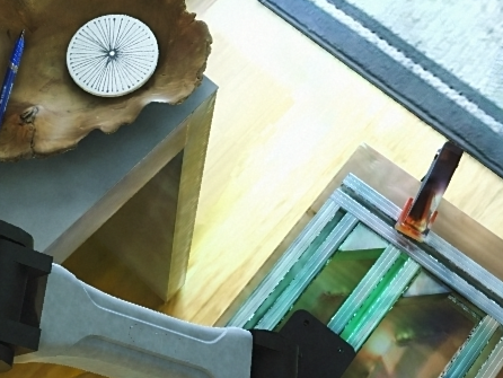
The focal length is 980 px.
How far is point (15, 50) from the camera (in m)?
1.095
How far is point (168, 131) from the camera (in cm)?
109.2
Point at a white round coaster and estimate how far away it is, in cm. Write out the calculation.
Position in the image: (100, 50)
Endpoints: (66, 55), (157, 55)
Size in pixels = 157 - 66 = 91 px
True size ≈ 10.4 cm
Depth = focal length · true size / size in pixels = 980 · 10.4 / 91 = 112.0 cm
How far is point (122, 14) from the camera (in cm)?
113.4
